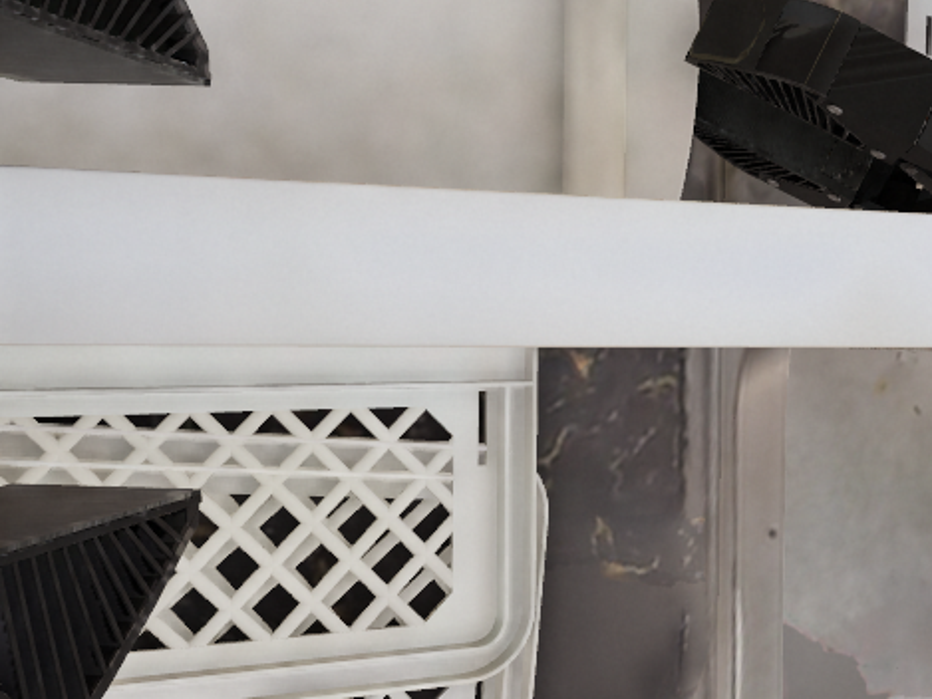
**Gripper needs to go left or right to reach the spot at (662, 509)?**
Right

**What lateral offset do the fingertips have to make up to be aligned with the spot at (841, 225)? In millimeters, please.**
92 millimeters to the right

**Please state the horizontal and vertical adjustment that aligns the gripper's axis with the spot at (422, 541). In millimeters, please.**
55 millimeters to the left / 85 millimeters down

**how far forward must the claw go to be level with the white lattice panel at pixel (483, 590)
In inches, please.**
12.5 inches

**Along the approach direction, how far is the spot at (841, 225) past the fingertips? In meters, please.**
0.058 meters

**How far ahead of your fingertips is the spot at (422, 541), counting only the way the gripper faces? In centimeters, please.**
31.5 centimeters

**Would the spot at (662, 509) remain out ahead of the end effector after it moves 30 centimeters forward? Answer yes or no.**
Yes

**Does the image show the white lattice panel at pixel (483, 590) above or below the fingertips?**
Below

